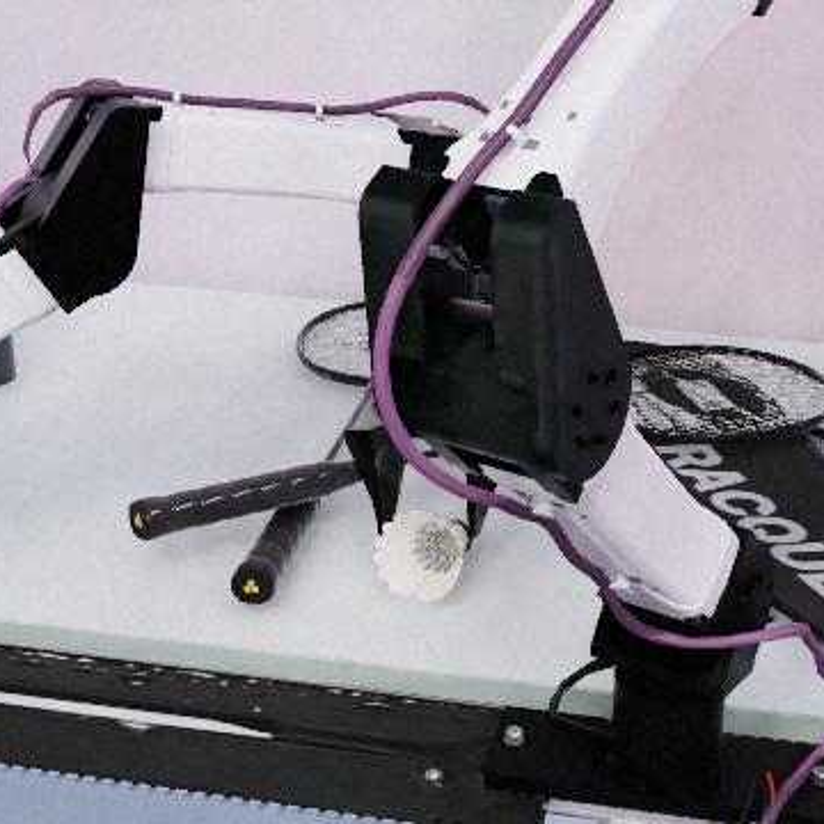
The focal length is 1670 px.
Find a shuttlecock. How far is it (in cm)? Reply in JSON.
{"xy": [454, 539], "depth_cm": 120.3}
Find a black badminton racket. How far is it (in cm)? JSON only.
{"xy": [289, 490], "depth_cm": 121.0}
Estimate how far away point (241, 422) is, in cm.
144.3
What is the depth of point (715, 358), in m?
1.558
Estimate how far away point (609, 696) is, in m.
1.046
